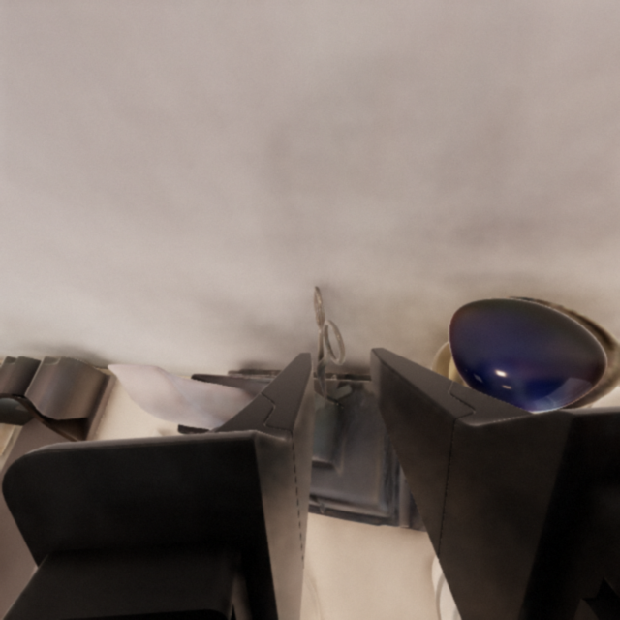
Camera distance of the small scissors near (x=320, y=304)? Answer in inches.

approx. 5.4 in

Identify the one closer to the camera: pixel (x=186, y=30) or the long grey tray near (x=89, y=393).

pixel (x=186, y=30)

nearer the camera? pixel (x=12, y=457) or pixel (x=275, y=480)

pixel (x=275, y=480)

Looking at this photo, what's the depth of pixel (x=64, y=145)? Answer in inches.

approx. 3.8 in

What's the distance from my viewpoint to pixel (x=431, y=200)? Answer in inches.

approx. 3.6 in

How far does pixel (x=303, y=451) lie from the point of view of this shot? Answer in inches.

approx. 2.8 in

